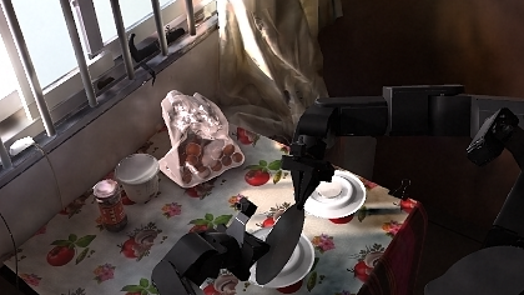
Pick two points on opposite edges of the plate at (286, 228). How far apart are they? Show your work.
Physical size ≈ 16.9 cm
Edges: (259, 284), (297, 210)
Apparent size = √((297 - 259)² + (284 - 210)²) = 83 px
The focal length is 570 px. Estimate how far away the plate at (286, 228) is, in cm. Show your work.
Depth = focal length · physical size / apparent size = 570 · 16.9 / 83 = 116.1 cm
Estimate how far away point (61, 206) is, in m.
1.563
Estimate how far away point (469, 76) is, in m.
1.962
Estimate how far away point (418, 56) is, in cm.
204.0
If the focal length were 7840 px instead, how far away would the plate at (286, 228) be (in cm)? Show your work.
Depth = focal length · physical size / apparent size = 7840 · 16.9 / 83 = 1596.3 cm
